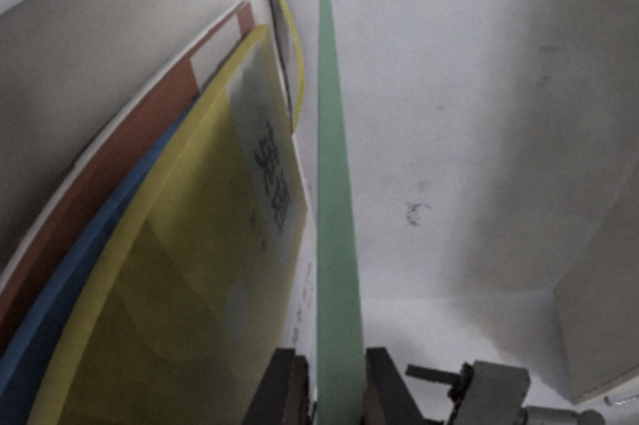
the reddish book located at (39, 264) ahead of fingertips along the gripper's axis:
0.7 cm
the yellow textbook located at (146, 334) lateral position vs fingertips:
Left 5.7 cm
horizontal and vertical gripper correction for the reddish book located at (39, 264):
Left 7.8 cm and up 2.3 cm
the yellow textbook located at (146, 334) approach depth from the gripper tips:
3.0 cm
